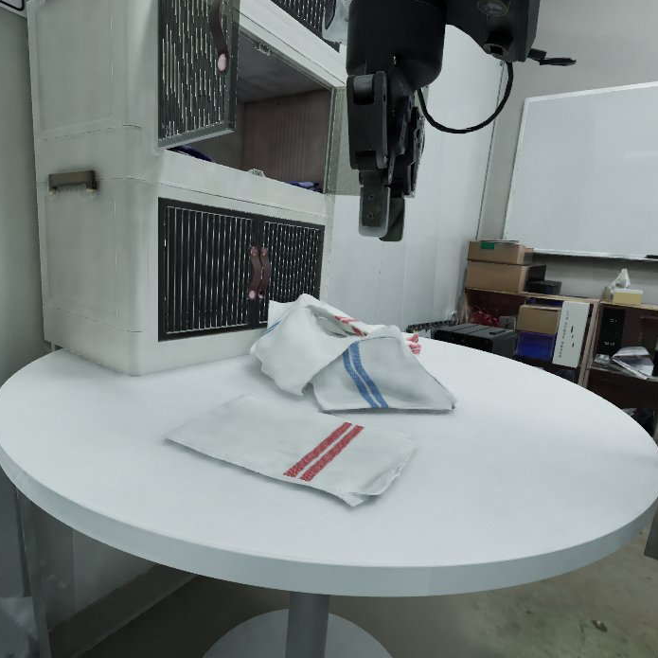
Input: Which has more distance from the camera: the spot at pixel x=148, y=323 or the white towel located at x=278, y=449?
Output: the spot at pixel x=148, y=323
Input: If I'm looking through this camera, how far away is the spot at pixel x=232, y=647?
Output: 38.0 inches
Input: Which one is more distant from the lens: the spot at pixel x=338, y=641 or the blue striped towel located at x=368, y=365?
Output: the spot at pixel x=338, y=641
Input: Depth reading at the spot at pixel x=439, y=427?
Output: 20.1 inches
